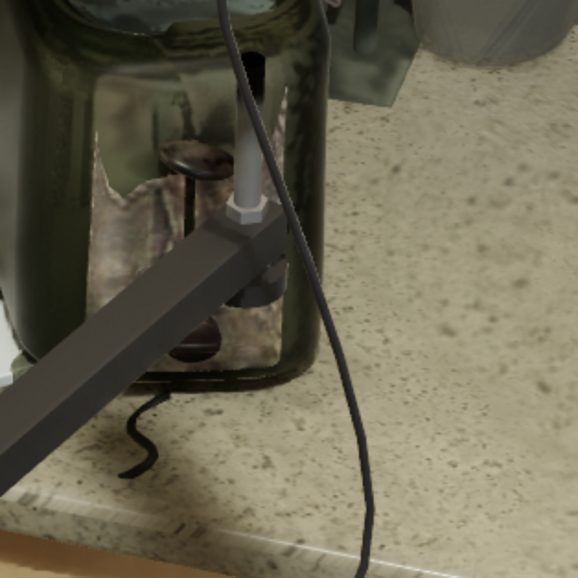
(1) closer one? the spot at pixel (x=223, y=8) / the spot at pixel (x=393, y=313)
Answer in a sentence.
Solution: Of the spot at pixel (x=393, y=313) and the spot at pixel (x=223, y=8), the one nearer the lens is the spot at pixel (x=223, y=8).
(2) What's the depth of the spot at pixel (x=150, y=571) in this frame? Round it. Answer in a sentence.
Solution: The spot at pixel (x=150, y=571) has a depth from the camera of 2.1 m.
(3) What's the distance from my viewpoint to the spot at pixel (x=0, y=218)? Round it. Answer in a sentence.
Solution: Looking through the camera, the spot at pixel (x=0, y=218) is about 2.1 m away.
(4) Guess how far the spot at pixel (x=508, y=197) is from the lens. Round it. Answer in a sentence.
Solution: Judging by eye, the spot at pixel (x=508, y=197) is 2.3 m from the camera.
